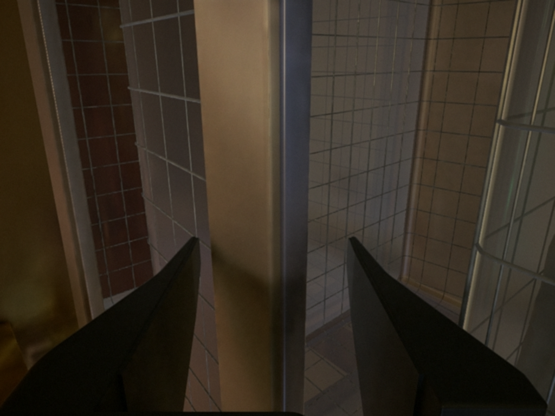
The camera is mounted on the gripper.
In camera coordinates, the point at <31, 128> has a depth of 66.6 cm.
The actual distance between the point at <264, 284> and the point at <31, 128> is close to 68.3 cm.
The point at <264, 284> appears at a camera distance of 13.0 cm.
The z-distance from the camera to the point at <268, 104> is 10.9 cm.
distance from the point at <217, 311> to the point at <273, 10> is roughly 10.8 cm
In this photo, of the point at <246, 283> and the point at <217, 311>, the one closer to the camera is the point at <246, 283>.
